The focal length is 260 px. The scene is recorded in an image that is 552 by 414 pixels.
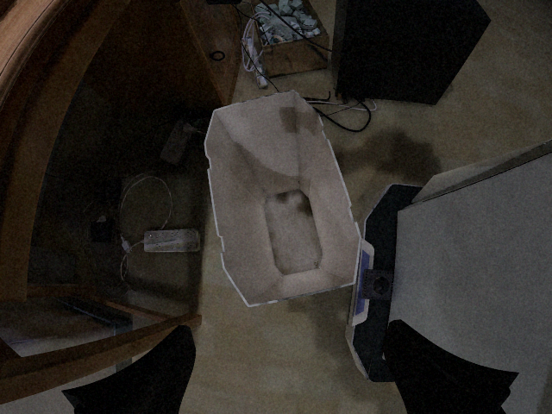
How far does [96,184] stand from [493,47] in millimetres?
2183

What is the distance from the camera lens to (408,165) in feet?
2.66

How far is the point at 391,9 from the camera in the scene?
47.9cm

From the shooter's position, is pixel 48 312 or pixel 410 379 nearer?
pixel 410 379

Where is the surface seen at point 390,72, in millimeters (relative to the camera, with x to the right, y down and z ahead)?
(375, -443, 715)

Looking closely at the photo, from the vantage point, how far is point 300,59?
2.842 ft

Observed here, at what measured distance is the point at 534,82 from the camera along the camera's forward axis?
84.1 cm

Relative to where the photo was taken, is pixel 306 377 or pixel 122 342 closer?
pixel 122 342

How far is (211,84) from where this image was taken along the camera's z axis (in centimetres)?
76.6

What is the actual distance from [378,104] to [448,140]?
12.20 inches

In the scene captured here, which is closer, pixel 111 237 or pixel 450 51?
pixel 450 51

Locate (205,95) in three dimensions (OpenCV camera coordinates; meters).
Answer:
(-0.246, -0.391, 0.828)

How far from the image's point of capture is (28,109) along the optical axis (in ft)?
0.57

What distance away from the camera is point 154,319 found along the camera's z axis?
657mm

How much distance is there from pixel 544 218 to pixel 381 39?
2.111 ft

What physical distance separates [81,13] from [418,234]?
26.39 inches

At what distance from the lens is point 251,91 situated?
93.9 centimetres

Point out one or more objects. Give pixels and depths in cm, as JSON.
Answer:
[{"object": "white bin", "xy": [251, 172], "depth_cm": 62.8}, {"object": "black power adapter", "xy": [104, 232], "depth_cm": 85.1}, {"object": "white power strip", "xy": [177, 243], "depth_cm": 79.8}]
